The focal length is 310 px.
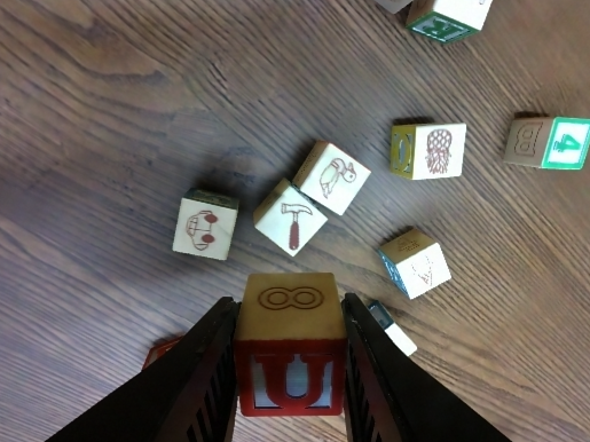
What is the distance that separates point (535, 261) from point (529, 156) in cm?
10.0

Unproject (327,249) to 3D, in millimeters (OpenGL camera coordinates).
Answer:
(22, -20, -216)

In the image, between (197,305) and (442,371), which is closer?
(197,305)

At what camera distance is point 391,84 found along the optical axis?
0.190 meters

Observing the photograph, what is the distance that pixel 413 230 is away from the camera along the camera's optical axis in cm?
21.7

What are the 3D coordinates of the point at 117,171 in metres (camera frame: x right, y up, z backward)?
(-0.103, 0.029, -0.181)

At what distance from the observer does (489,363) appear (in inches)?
10.70

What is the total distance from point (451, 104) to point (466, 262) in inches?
4.60

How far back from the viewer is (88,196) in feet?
0.600

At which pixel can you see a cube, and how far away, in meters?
(291,344), 0.079 meters

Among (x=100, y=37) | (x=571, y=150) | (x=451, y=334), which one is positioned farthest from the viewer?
(x=451, y=334)

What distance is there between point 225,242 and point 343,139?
9.6 centimetres

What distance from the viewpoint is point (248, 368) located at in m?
0.082

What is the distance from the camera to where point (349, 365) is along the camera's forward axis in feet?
0.305

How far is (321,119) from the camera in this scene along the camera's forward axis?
190 millimetres

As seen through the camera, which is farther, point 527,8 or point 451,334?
point 451,334

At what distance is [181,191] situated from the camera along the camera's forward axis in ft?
0.623
